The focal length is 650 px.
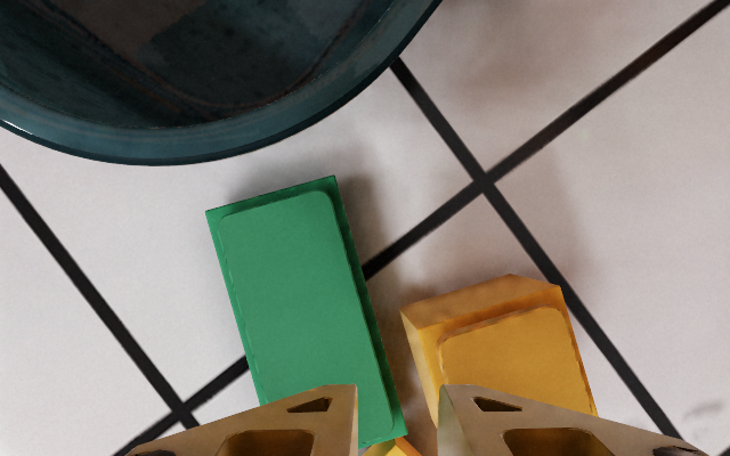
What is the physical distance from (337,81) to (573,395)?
0.261 ft

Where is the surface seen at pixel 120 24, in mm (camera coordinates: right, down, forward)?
(-61, -51, 164)

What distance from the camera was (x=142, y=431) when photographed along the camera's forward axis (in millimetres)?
170

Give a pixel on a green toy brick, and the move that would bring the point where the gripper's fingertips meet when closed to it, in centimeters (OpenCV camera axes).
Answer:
[302, 243], offset (-1.9, -2.6, 4.4)

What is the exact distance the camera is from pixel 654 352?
17.7cm

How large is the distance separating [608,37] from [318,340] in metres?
0.112

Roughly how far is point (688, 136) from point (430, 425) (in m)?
0.105

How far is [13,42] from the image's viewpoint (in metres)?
0.139

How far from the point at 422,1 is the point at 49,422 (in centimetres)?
14.2

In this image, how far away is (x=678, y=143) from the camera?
17.8cm

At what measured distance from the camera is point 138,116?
0.498ft

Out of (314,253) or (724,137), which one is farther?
(724,137)

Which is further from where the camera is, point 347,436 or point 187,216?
point 187,216

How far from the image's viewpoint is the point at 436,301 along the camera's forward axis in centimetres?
16.4

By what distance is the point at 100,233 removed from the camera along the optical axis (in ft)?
0.558

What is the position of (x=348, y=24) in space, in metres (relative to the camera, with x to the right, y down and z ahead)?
(-0.004, -0.051, 0.165)

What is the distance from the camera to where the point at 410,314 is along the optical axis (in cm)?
15.7

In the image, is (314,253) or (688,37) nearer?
(314,253)
